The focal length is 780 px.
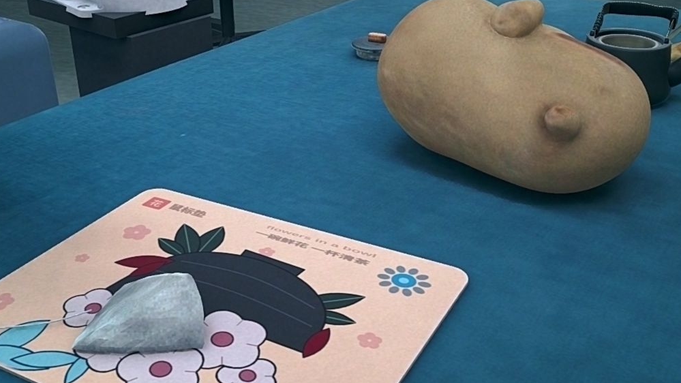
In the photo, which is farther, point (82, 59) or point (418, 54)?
point (82, 59)

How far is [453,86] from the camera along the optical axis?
0.584 meters

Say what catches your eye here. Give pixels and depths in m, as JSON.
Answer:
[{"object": "tea bag", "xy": [152, 322], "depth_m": 0.433}, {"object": "brown plush toy", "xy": [564, 111], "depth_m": 0.538}, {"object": "black kettle", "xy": [649, 67], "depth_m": 0.750}]

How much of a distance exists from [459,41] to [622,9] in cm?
33.6

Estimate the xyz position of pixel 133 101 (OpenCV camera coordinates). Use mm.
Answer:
(-211, -91, 789)

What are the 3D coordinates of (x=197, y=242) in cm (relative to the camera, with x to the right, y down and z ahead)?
(-9.9, 3.6, 53.7)

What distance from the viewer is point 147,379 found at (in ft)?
1.355

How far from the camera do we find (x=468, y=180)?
629 mm

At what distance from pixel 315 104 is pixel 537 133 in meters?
0.282

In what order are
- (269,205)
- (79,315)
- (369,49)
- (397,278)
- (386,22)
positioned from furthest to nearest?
(386,22), (369,49), (269,205), (397,278), (79,315)

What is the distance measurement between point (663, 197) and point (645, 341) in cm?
19.0

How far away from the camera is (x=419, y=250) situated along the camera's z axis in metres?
0.535

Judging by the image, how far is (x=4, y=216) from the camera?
576 millimetres

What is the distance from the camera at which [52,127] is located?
730mm

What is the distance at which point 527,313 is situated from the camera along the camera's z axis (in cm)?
47.1

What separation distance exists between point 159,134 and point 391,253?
0.292 meters

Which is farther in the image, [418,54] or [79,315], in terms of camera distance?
[418,54]

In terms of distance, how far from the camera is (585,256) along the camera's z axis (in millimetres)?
528
